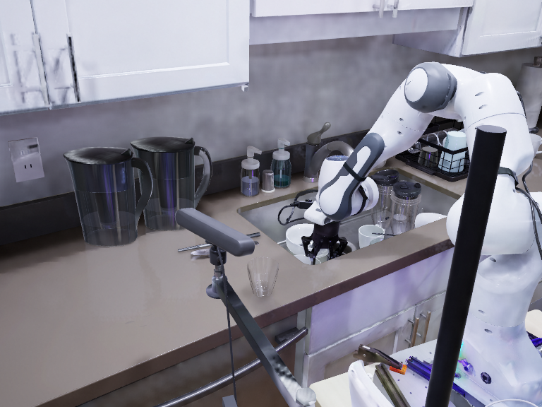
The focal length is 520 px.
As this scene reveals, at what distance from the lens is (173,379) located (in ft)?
3.67

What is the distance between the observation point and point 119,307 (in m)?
1.19

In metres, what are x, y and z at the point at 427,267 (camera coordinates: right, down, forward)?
(0.459, 0.187, 1.528)

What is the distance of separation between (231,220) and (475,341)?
0.80 m

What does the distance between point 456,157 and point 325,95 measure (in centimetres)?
53.2

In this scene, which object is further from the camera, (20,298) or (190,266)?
(190,266)

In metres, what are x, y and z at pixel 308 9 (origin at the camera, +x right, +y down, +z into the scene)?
(0.095, -0.489, 1.315)

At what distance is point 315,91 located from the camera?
185.9cm

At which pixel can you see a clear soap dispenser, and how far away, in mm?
(247, 184), 1706 mm

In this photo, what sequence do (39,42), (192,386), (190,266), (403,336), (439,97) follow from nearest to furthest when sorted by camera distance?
1. (39,42)
2. (439,97)
3. (192,386)
4. (190,266)
5. (403,336)

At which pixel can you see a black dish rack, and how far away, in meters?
(414, 163), 2.034 meters

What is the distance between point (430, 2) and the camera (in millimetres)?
1550

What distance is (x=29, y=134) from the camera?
1.36 m

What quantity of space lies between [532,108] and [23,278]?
219.5 cm

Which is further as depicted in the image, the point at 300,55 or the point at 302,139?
the point at 302,139

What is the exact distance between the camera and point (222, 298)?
895 millimetres

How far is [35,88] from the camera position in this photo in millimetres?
1026

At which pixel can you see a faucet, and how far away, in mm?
(312,164), 1812 mm

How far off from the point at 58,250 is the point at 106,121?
38.0 cm

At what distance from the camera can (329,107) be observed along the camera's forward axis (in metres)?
1.93
